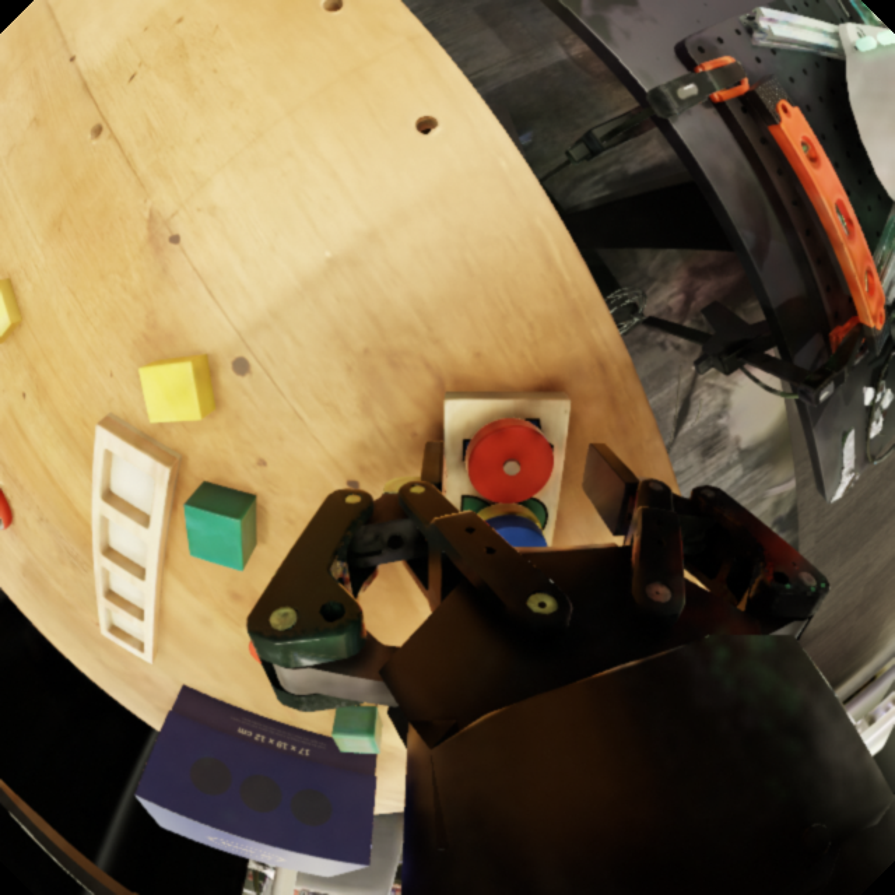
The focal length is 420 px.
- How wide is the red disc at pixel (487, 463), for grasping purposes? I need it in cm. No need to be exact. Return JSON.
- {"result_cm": 4}
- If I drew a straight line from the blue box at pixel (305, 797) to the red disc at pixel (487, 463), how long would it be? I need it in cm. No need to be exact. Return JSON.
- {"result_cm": 32}
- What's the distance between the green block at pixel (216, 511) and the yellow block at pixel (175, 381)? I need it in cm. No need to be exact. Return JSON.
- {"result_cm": 6}
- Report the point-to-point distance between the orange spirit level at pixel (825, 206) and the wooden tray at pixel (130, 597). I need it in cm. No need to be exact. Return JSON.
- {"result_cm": 56}
